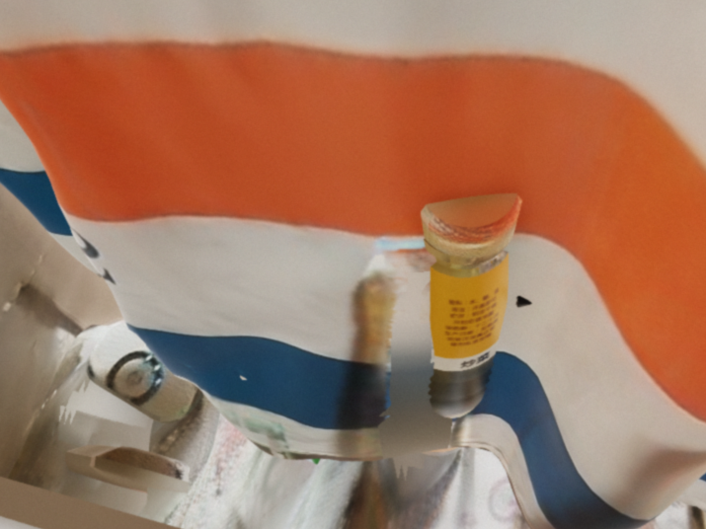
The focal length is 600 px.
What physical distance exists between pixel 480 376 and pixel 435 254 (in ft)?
0.327

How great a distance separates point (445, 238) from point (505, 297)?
2.15 inches

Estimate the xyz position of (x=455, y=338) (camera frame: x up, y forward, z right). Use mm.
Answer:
(-29, 238, 41)

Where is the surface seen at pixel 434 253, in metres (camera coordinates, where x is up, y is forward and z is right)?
(0.004, 0.199, 0.027)

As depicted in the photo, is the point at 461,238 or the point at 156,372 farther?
the point at 156,372

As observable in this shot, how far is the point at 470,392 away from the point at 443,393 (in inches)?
0.51

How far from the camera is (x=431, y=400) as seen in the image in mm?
293

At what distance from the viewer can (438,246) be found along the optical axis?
0.637ft

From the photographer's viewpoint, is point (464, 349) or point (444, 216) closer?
point (444, 216)

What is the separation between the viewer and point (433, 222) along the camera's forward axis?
186 millimetres

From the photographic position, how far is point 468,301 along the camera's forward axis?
21.7 centimetres

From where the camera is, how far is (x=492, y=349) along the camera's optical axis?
25.8cm

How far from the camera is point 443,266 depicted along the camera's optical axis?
0.680 ft

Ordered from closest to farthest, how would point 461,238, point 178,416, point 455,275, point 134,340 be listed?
point 461,238
point 455,275
point 178,416
point 134,340

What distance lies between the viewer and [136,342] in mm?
464

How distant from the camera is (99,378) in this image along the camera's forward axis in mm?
450

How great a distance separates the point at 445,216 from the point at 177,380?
1.055ft
